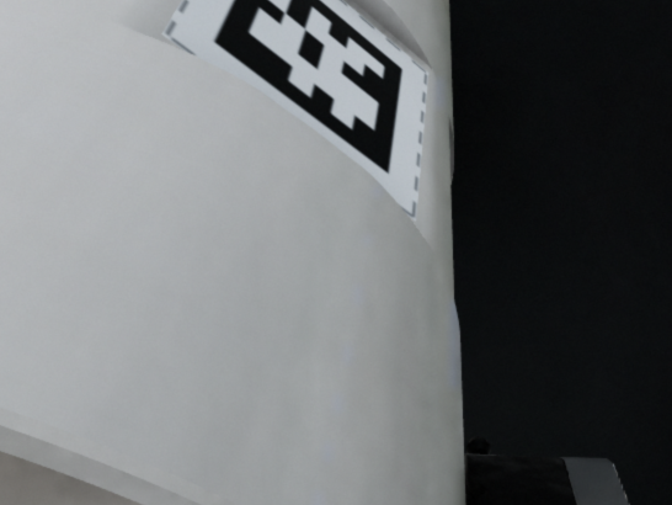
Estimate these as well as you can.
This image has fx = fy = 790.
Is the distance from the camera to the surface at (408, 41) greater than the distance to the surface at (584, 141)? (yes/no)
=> no
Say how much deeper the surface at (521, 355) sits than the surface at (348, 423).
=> 4.7 inches
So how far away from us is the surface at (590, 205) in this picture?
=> 6.2 inches
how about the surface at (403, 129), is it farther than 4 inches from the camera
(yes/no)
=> no
